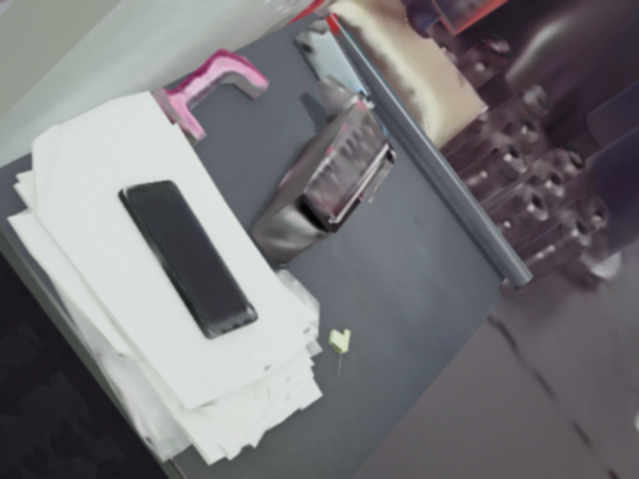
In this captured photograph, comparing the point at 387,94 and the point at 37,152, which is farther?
the point at 387,94

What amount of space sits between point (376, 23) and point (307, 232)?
5.308 feet

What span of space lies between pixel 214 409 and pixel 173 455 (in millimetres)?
70

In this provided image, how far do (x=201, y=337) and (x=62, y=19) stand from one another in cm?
39.1

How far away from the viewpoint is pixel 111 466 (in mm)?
1336

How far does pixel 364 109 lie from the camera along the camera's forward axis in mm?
1666

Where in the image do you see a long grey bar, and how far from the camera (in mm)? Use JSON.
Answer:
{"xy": [497, 244], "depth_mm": 1860}

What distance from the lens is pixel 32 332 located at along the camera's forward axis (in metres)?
1.320

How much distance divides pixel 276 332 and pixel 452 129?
5.488 ft

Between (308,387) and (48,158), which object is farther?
(308,387)

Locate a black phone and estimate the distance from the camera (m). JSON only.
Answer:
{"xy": [163, 225], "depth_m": 1.394}

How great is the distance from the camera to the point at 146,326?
1.319 metres

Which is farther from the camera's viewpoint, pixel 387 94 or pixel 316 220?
pixel 387 94

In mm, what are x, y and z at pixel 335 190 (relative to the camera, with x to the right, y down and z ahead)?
(18, -54, 1541)

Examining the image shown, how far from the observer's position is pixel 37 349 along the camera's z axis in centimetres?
132.6

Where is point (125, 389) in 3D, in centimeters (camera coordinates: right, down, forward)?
(-17.8, 13.8, 129.1)

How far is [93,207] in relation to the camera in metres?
1.349

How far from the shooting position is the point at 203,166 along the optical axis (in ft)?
4.949

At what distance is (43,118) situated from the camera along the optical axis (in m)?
1.283
